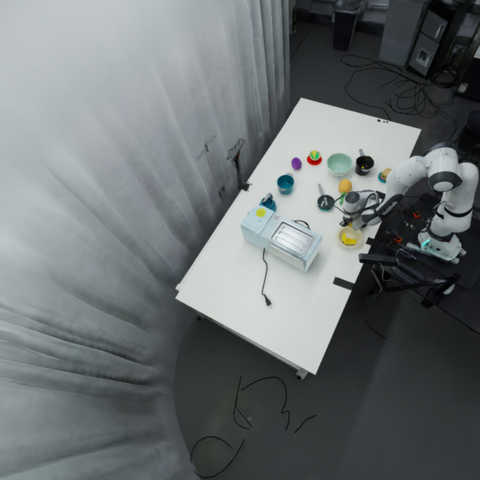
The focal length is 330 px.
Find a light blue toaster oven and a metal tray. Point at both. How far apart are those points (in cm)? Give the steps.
Light blue toaster oven: at (262, 229), depth: about 193.7 cm
Metal tray: at (289, 234), depth: about 191.6 cm
Gap across the image: about 15.5 cm
Depth gap = 193.7 - 191.6 = 2.1 cm
Total distance = sqrt(gap across the image^2 + depth gap^2) = sqrt(15.5^2 + 2.1^2) = 15.6 cm
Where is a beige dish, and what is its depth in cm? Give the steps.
Location: (350, 234)
Edges: (336, 234), (362, 241)
Apparent size = sqrt((362 - 336)^2 + (241 - 234)^2) = 27 px
Physical size: about 16.0 cm
Depth = focal length * physical size / apparent size = 330 * 16.0 / 27 = 195.6 cm
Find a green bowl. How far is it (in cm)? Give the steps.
Location: (334, 162)
Edges: (328, 169), (351, 158)
Apparent size = sqrt((351 - 328)^2 + (169 - 158)^2) = 25 px
Physical size: about 17.4 cm
Depth = focal length * physical size / apparent size = 330 * 17.4 / 25 = 229.7 cm
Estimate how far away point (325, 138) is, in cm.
243.9
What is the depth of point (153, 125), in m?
1.568
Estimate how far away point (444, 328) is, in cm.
248.3
